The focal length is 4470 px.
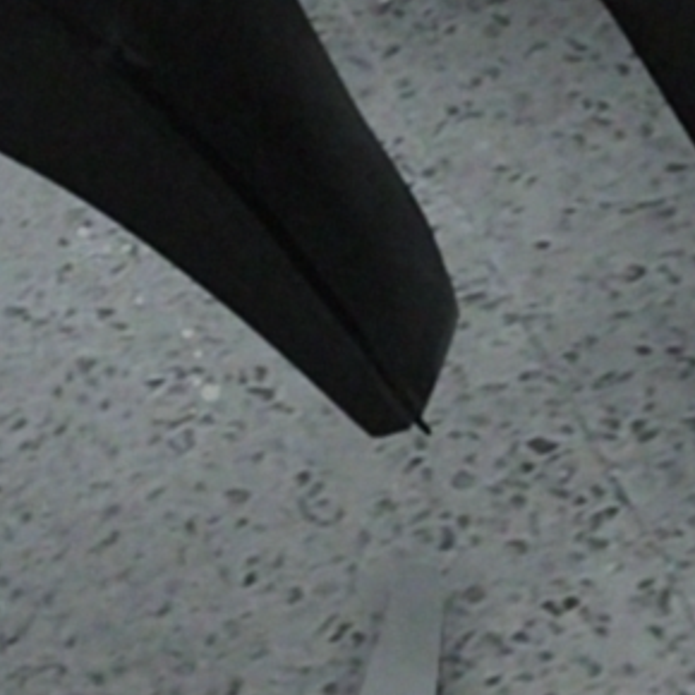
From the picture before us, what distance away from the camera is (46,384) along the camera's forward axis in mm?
581

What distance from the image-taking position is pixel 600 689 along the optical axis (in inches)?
21.37

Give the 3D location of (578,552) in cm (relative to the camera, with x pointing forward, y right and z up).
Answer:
(55.6, 2.9, -2.5)

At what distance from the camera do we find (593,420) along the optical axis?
1.864 feet

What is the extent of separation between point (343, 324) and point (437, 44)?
0.173 meters

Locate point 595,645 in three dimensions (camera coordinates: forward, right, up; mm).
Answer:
(547, 30, -37)

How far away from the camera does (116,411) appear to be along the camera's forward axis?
0.577 m

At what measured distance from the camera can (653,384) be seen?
57.1 cm

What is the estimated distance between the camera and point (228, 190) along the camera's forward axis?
0.432 metres

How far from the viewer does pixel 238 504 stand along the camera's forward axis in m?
0.566

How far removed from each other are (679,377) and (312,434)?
1.87 inches

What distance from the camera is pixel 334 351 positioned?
442 millimetres

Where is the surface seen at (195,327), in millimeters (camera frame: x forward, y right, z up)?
(584, -20, 3)

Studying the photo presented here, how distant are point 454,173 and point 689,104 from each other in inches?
7.16

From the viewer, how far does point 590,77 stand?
604mm
